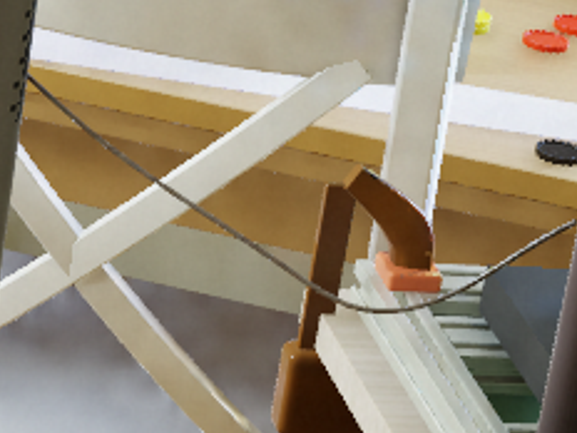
1. distance camera the surface at x=523, y=65
In cm, please. Roughly is fine.
262cm
2. How far is the surface at x=406, y=155 from where the picture was taken? In cm, please. Roughly is fine.
231cm
3. Is the camera more than 600cm away from the surface at x=6, y=394? True or false?
false
